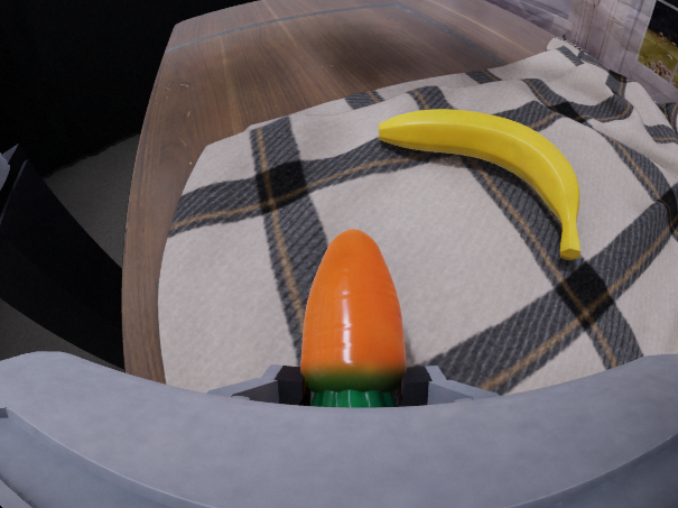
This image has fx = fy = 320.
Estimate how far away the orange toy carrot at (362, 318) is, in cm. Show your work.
True size ≈ 3.5 cm
Opposite edges: (304, 318), (402, 318)
Size in the image = 402 - 304 = 98 px
Depth = focal length × true size / size in the image = 320 × 3.5 / 98 = 11.4 cm
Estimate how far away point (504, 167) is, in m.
0.233
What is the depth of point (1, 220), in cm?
21.7
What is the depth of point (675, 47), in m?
0.297
